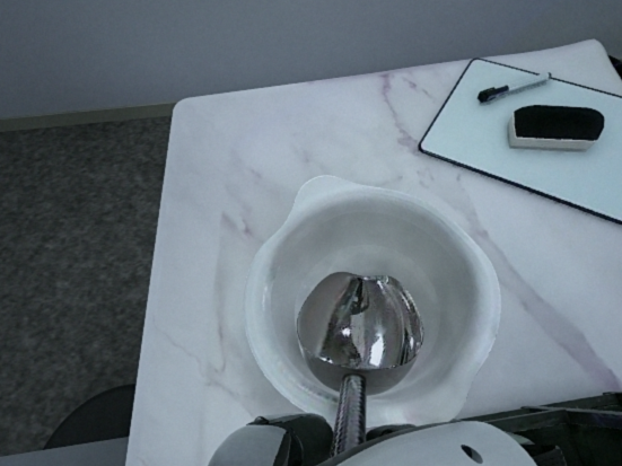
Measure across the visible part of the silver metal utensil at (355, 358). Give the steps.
Physical span ~ 9.5 cm
Opposite edges: (311, 371), (423, 340)
Span in pixels = sqrt((423 - 311)**2 + (371 - 340)**2) = 116 px
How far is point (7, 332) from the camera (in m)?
1.185
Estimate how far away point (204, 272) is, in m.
0.434
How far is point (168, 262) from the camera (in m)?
0.444
